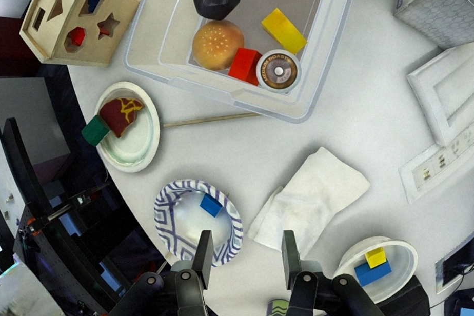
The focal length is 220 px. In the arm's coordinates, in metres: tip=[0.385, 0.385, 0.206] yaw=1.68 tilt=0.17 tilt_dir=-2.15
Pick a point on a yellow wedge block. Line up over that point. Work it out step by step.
Yellow wedge block: at (283, 31)
Going straight down, the gripper lands at: (265, 167)
Error right in the image ≈ 0.024 m
Error up in the image ≈ 0.184 m
Image right, in the arm's axes = (cos(yaw), sin(yaw)) = (cos(1.68), sin(1.68)) = (-0.109, 0.994)
Image up, in the arm's axes = (-sin(yaw), cos(yaw)) = (-0.994, -0.109)
Move = error right × image right + error up × image up = 0.024 × (-0.109, 0.994) + 0.184 × (-0.994, -0.109) = (-0.186, 0.004) m
Goal = tip + move = (0.385, 0.385) + (-0.186, 0.004) = (0.199, 0.389) m
Distance to move = √((-0.186)² + 0.004²) = 0.186 m
Lined up already (within 0.02 m)? 0.186 ≥ 0.02, so no
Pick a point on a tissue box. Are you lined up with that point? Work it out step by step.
Tissue box: at (431, 5)
Going straight down, the gripper lands at: (265, 167)
Error right in the image ≈ 0.209 m
Error up in the image ≈ 0.228 m
Image right, in the arm's axes = (cos(yaw), sin(yaw)) = (cos(1.68), sin(1.68)) = (-0.109, 0.994)
Image up, in the arm's axes = (-sin(yaw), cos(yaw)) = (-0.994, -0.109)
Move = error right × image right + error up × image up = 0.209 × (-0.109, 0.994) + 0.228 × (-0.994, -0.109) = (-0.249, 0.183) m
Goal = tip + move = (0.385, 0.385) + (-0.249, 0.183) = (0.136, 0.568) m
Distance to move = √((-0.249)² + 0.183²) = 0.309 m
Lined up (within 0.02 m)? 0.309 ≥ 0.02, so no
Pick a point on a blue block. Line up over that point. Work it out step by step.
Blue block: at (364, 268)
Going straight down, the gripper lands at: (265, 167)
Error right in the image ≈ 0.181 m
Error up in the image ≈ -0.177 m
Image right, in the arm's axes = (cos(yaw), sin(yaw)) = (cos(1.68), sin(1.68)) = (-0.109, 0.994)
Image up, in the arm's axes = (-sin(yaw), cos(yaw)) = (-0.994, -0.109)
Move = error right × image right + error up × image up = 0.181 × (-0.109, 0.994) + (-0.177) × (-0.994, -0.109) = (0.156, 0.199) m
Goal = tip + move = (0.385, 0.385) + (0.156, 0.199) = (0.541, 0.584) m
Distance to move = √(0.156² + 0.199²) = 0.253 m
Lined up already (within 0.02 m)? 0.253 ≥ 0.02, so no
